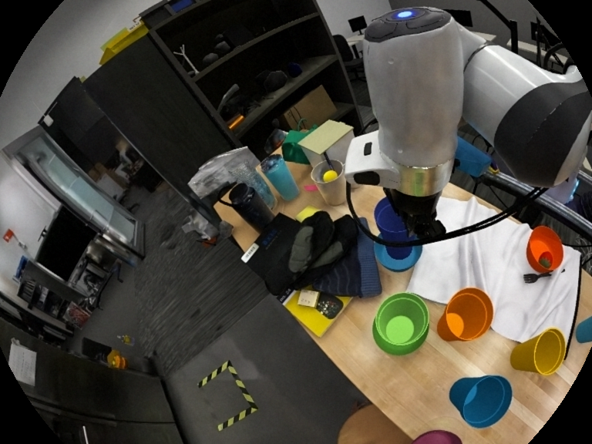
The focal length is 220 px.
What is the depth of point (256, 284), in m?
1.92
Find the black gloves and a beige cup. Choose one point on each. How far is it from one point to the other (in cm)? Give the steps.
Black gloves: pixel (318, 253), depth ≈ 55.8 cm
Beige cup: pixel (331, 180), depth ≈ 59.7 cm
Offset across the image ≈ 19.7 cm
Depth offset = 59.7 - 55.8 = 3.9 cm
Total distance = sqrt(offset across the image^2 + depth offset^2) = sqrt(19.7^2 + 3.9^2) = 20.1 cm
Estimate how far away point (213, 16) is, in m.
0.97
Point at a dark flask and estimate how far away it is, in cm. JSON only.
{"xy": [239, 196], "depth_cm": 61.5}
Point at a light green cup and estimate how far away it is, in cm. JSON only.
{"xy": [398, 317], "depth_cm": 42.5}
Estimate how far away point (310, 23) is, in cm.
109.4
